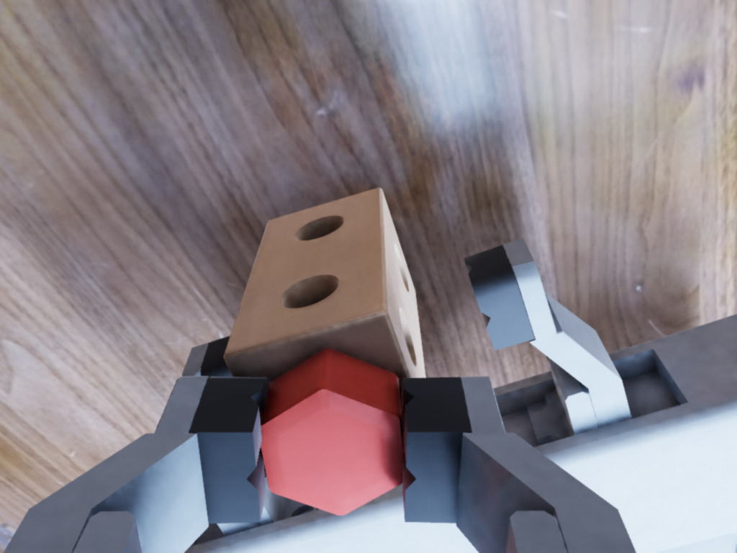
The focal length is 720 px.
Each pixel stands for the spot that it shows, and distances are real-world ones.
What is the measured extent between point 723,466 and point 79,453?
34.5cm

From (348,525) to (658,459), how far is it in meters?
0.075

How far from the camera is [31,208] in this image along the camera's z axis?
0.298 meters

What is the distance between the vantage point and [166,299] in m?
0.342

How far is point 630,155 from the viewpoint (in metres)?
0.331

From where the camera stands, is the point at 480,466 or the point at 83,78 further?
the point at 83,78

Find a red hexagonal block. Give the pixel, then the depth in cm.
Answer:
(355, 435), 11.4 cm

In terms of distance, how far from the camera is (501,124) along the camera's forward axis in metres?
0.308

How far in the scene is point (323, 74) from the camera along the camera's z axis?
0.280 meters

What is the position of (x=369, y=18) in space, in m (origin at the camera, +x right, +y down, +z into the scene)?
(0.000, -0.096, 0.268)

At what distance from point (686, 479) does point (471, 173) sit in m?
0.181

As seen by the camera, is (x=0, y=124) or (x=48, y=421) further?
(x=48, y=421)

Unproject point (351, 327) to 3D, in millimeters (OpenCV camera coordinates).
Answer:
(-3, 9, 120)

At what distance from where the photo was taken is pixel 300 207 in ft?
1.049

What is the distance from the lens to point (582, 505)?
0.090 metres

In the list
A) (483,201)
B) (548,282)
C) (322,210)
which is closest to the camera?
(322,210)

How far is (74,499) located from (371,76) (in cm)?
22.3

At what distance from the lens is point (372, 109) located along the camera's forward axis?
29.4 cm
